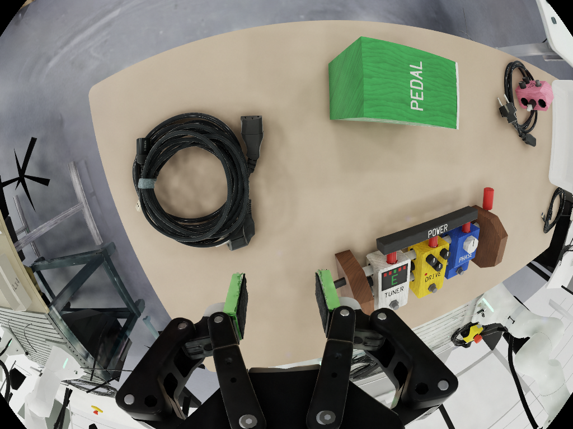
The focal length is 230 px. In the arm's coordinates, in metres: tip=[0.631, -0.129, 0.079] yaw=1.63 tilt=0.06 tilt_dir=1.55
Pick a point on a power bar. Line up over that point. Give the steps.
Power bar: at (383, 242)
Where the gripper would land: (271, 206)
Error right in the picture ≈ 0.143 m
Error up in the picture ≈ -0.045 m
Picture right, in the arm's axes = (cos(yaw), sin(yaw)) = (cos(1.63), sin(1.63)) = (-0.059, 0.998)
Picture up, in the arm's axes = (-sin(yaw), cos(yaw)) = (-0.998, -0.059)
Move = error right * picture right + error up * picture up = 0.143 * (-0.059, 0.998) + (-0.045) * (-0.998, -0.059) = (0.036, 0.145) m
Goal = tip + move = (0.631, -0.129) + (0.036, 0.145) = (0.667, 0.016) m
Length of the move = sqrt(0.036^2 + 0.145^2) = 0.149 m
Lined up before the move (within 0.02 m)? 0.149 >= 0.02, so no
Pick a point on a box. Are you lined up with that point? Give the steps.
Box: at (423, 95)
Where the gripper would land: (271, 206)
Error right in the picture ≈ 0.141 m
Error up in the picture ≈ 0.136 m
Picture right, in the arm's axes = (cos(yaw), sin(yaw)) = (cos(1.63), sin(1.63)) = (-0.059, 0.998)
Picture up, in the arm's axes = (-sin(yaw), cos(yaw)) = (-0.998, -0.059)
Move = error right * picture right + error up * picture up = 0.141 * (-0.059, 0.998) + 0.136 * (-0.998, -0.059) = (-0.144, 0.133) m
Goal = tip + move = (0.631, -0.129) + (-0.144, 0.133) = (0.487, 0.004) m
Length of the move = sqrt((-0.144)^2 + 0.133^2) = 0.196 m
Lined up (within 0.02 m)? 0.196 >= 0.02, so no
